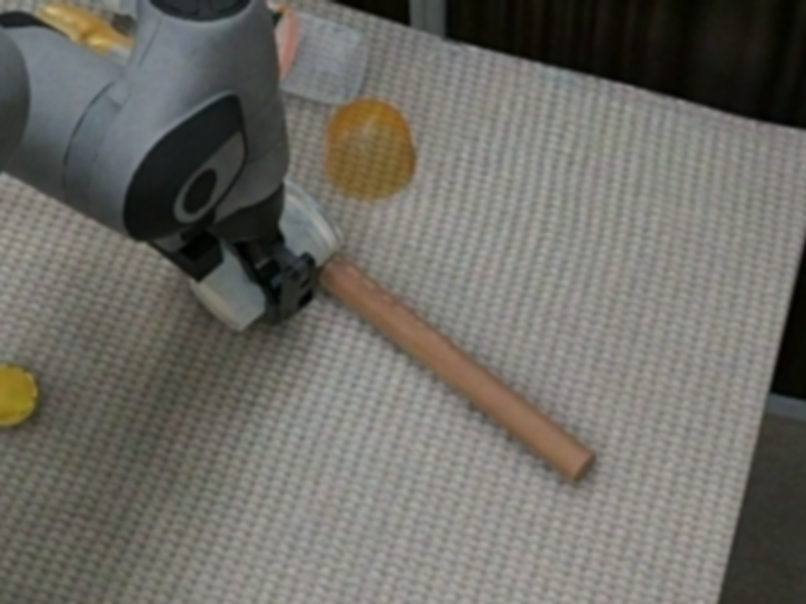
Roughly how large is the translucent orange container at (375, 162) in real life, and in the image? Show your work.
Real size: about 8.0 cm
Edge pixels: (369, 99), (369, 200)
Size in the image = 200 - 99 = 101 px
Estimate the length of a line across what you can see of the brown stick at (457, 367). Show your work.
Real size: about 27.0 cm
Edge pixels: (326, 264), (588, 471)
Size in the image = sqrt((588 - 326)^2 + (471 - 264)^2) = 334 px
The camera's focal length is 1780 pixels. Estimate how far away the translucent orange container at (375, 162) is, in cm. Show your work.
Distance from the camera = focal length * real size / size in the image = 1780 * 8.0 / 101 = 141.0 cm
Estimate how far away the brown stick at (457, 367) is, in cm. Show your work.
Distance from the camera = focal length * real size / size in the image = 1780 * 27.0 / 334 = 143.9 cm
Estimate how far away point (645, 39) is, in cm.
168.3
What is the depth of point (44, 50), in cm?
110.5
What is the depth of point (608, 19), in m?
1.669
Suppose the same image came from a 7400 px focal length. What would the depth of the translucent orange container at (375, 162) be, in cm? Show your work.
Distance from the camera = focal length * real size / size in the image = 7400 * 8.0 / 101 = 586.1 cm
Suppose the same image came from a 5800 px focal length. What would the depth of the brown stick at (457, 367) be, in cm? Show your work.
Distance from the camera = focal length * real size / size in the image = 5800 * 27.0 / 334 = 468.9 cm
